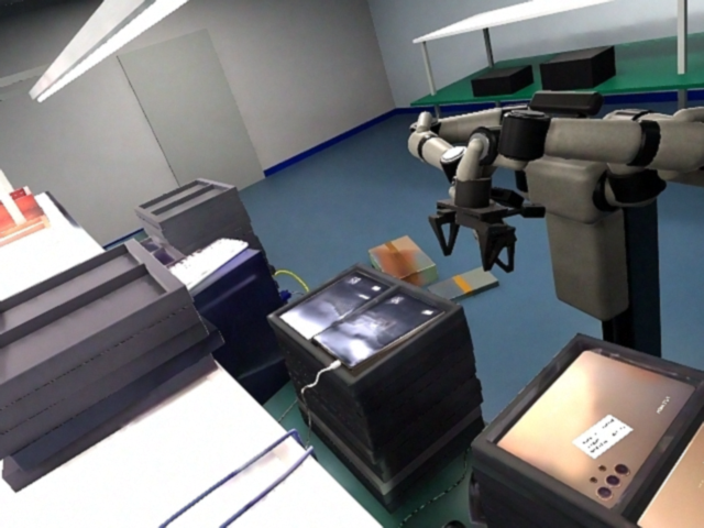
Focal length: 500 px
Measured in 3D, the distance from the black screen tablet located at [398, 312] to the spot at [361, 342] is 5 in.
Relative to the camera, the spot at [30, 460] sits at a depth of 26 in.
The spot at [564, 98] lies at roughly 41 in from the camera.
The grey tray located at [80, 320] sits 31 in from the camera.
